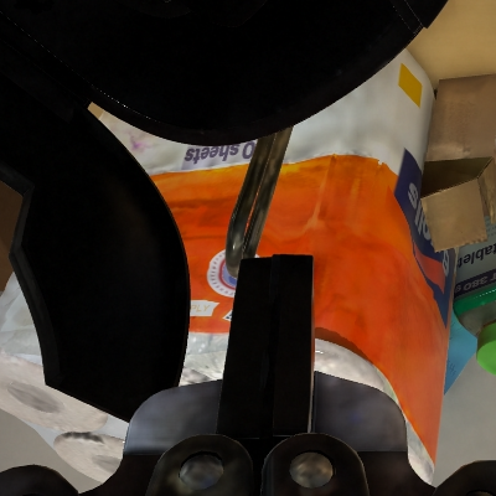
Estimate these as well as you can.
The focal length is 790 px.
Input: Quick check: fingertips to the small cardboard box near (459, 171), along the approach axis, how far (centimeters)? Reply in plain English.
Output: Only counting the approach direction, the small cardboard box near (459, 171) is forward of the fingertip plane by 38.1 centimeters.
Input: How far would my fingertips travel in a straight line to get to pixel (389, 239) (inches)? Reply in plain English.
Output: Measured at the fingertips, my distance to pixel (389, 239) is 15.3 inches.
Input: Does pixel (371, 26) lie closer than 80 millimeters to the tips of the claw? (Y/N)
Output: N
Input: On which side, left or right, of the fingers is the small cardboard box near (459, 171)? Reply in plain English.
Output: To reach the small cardboard box near (459, 171), the hand has to go right.
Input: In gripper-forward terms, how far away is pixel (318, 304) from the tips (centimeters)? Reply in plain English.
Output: The gripper's remaining advance to be level with pixel (318, 304) is 25.7 centimeters.
